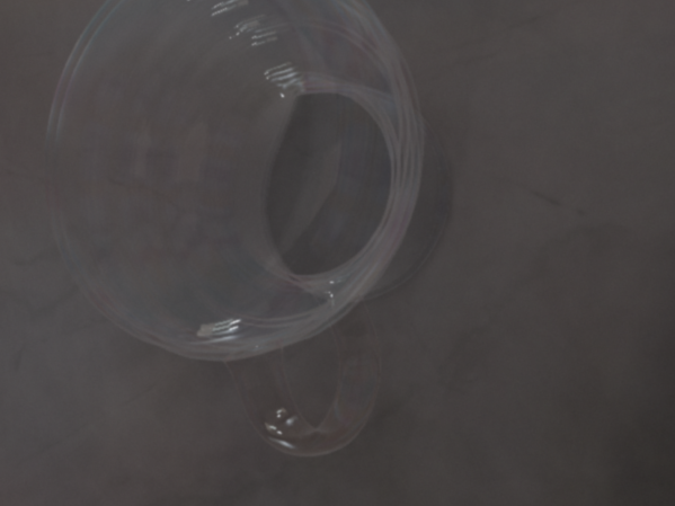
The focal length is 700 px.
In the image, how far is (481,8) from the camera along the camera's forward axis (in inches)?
9.31

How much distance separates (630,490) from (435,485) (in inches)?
2.35

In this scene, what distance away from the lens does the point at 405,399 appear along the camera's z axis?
0.782 feet

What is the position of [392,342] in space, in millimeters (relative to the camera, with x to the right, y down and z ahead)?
(19, 31, 242)

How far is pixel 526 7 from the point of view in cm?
22.9

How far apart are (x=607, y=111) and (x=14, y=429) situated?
0.975ft

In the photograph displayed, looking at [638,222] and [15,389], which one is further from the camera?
[15,389]

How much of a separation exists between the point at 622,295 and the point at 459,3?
0.363ft

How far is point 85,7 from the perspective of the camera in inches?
13.04

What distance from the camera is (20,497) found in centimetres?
32.8

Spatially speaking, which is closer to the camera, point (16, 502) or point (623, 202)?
point (623, 202)

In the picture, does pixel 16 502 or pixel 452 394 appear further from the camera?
pixel 16 502

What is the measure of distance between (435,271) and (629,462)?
8.2cm

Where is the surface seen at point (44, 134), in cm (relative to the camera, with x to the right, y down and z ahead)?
(-14.3, -5.8, 33.9)

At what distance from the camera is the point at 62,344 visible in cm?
32.2

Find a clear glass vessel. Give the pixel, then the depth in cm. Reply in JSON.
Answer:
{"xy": [240, 94], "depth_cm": 16.0}

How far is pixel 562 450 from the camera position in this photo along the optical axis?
21.3 cm

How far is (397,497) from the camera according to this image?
23.7 cm
